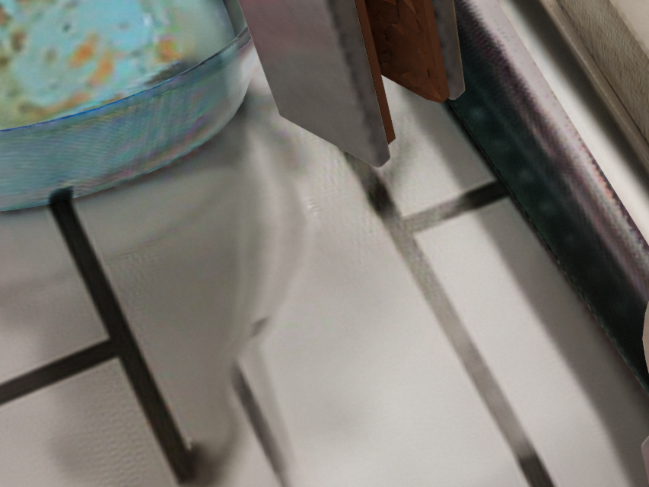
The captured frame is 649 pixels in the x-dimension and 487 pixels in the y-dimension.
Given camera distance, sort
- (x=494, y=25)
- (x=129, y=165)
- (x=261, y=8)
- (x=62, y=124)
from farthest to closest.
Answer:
(x=494, y=25) → (x=129, y=165) → (x=62, y=124) → (x=261, y=8)

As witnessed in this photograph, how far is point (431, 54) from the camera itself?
0.352m

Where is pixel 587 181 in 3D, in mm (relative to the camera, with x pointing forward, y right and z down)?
(456, 63, -15)

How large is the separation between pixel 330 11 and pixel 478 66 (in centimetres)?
15.5

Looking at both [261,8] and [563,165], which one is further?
[563,165]

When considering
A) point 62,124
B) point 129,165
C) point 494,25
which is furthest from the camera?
point 494,25

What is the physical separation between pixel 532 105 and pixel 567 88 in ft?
0.119

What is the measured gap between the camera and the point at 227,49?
423mm

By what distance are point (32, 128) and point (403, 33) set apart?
10.0 cm

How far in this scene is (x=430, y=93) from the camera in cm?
36.0

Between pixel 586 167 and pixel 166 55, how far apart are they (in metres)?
0.107

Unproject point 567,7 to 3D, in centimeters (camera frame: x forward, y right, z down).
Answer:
(47.1, 6.0, -5.8)

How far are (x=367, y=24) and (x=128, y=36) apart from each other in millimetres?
155

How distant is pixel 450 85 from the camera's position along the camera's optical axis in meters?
0.359

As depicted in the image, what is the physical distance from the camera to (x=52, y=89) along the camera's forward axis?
47.0cm

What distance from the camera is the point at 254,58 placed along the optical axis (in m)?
0.447

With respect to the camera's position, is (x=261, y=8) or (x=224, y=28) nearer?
(x=261, y=8)

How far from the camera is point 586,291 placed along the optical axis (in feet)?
1.445

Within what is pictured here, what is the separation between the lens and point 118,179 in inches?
17.95

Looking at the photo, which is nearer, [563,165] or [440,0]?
[440,0]

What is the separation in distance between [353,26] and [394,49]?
0.032 metres

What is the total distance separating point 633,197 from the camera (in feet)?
1.364

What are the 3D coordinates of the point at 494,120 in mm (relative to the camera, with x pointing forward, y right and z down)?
(465, 42, -30)
